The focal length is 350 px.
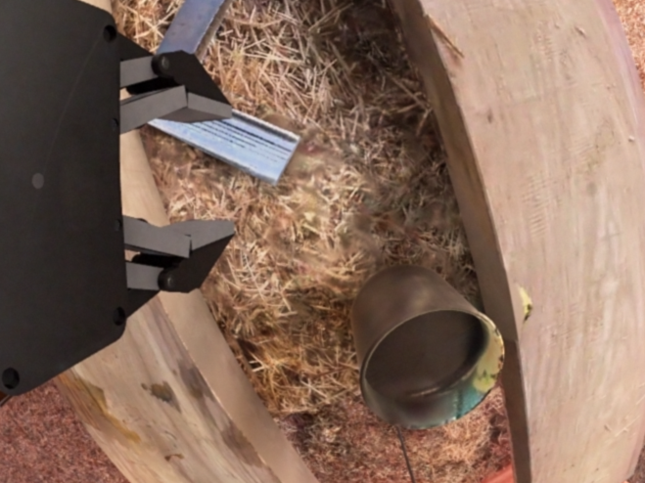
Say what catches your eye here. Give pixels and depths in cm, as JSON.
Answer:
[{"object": "pale plank", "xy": [538, 163], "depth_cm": 19.0}]

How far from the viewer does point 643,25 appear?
0.844 m

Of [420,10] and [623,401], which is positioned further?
[623,401]

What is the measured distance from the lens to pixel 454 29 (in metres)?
0.174

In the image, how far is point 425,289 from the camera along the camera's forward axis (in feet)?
0.706

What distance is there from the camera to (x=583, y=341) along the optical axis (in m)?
0.218

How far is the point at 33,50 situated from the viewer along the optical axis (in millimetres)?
43

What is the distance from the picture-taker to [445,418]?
0.674 feet

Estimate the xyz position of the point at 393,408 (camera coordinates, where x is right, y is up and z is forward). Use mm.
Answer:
(47, -117, 219)

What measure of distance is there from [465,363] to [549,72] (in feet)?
0.700

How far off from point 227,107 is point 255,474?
0.290m

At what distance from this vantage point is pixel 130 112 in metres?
0.089

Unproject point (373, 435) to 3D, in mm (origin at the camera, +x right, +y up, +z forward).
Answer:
(168, -718, 1128)

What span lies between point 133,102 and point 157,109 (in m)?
0.012

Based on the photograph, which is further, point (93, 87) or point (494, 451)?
point (494, 451)

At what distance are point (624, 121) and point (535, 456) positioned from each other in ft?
1.025

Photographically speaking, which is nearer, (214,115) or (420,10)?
(214,115)

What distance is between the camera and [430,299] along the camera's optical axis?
0.199 meters
